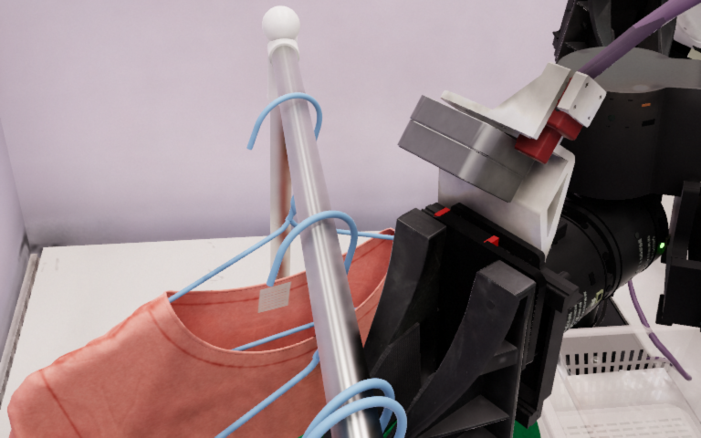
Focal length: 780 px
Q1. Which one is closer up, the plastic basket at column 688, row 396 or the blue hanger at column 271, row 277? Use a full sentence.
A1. Looking at the plastic basket at column 688, row 396 and the blue hanger at column 271, row 277, the camera sits closer to the blue hanger.

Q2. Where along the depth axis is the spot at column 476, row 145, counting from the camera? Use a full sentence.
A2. Measured from the camera, the spot at column 476, row 145 is 293 millimetres away.

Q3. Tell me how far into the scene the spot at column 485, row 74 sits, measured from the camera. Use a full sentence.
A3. Looking through the camera, the spot at column 485, row 74 is about 1215 millimetres away.

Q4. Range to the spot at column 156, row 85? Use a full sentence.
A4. The spot at column 156, row 85 is at a depth of 1136 millimetres.

